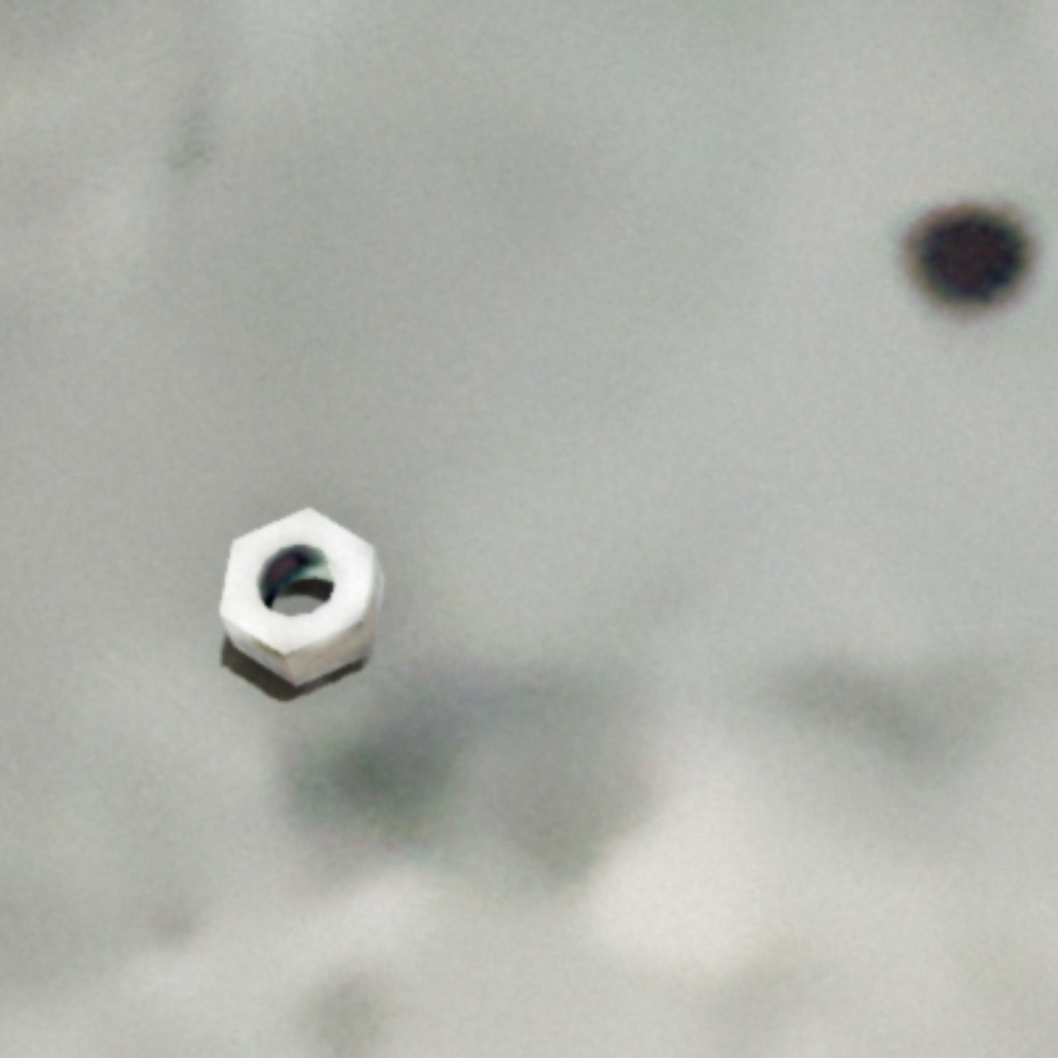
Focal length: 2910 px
What's the small nut's width, in centimeters? Answer in JSON.
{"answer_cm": 1.7}
Compute the depth of the small nut in camera coordinates. In centimeters, please. Answer in JSON.
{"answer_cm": 29.0}
